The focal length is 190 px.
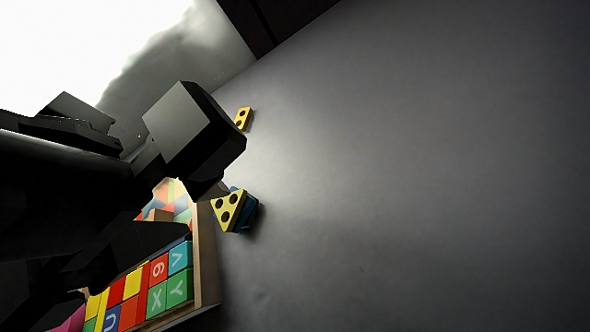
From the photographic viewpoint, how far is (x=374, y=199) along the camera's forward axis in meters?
0.185

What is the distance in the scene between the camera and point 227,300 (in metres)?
0.207

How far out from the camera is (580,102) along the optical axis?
0.150 m

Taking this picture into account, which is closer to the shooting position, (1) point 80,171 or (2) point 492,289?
(1) point 80,171

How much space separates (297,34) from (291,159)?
10.64 inches

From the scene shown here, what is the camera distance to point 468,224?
0.148 meters

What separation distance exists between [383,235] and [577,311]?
0.107 m

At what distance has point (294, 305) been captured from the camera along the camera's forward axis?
6.96 inches

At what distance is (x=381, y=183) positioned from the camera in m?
0.188

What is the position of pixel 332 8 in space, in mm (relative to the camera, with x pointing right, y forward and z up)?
(69, 351, 290)

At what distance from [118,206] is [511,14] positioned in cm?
38.5

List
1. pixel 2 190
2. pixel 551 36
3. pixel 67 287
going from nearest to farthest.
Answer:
pixel 2 190 < pixel 67 287 < pixel 551 36

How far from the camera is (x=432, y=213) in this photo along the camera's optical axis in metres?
0.161

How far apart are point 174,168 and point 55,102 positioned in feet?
0.294

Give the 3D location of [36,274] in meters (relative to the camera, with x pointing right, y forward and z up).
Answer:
(-0.156, 0.115, -0.065)

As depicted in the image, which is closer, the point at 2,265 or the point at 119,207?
the point at 119,207

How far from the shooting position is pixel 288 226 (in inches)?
8.34
